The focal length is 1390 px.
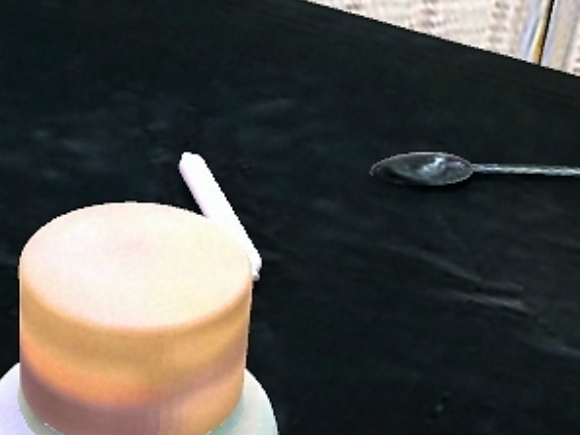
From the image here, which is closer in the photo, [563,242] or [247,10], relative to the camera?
[563,242]

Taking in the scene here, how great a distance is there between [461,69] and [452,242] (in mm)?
165

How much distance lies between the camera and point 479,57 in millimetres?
727

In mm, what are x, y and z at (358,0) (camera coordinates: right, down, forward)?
(52, -166, 1068)

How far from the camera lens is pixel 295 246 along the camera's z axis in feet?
1.847

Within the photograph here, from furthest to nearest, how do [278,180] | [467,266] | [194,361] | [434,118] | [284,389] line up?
[434,118], [278,180], [467,266], [284,389], [194,361]

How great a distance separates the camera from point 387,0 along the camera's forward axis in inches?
42.47

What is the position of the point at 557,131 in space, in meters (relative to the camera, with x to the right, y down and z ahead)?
(0.128, -0.041, 0.667)

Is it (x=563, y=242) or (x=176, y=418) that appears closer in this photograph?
(x=176, y=418)

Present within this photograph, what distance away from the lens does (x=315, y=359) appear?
50.0 centimetres

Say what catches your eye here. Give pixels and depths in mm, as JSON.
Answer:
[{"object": "silver metal spoon", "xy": [452, 172], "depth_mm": 613}]

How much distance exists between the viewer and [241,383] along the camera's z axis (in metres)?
0.250

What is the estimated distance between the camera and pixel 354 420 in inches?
18.60

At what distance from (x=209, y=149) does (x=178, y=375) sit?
1.308ft

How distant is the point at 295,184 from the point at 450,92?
4.94 inches

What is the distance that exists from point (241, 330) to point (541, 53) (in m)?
0.963

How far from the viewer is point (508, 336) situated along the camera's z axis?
522mm

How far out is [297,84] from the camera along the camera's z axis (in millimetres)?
689
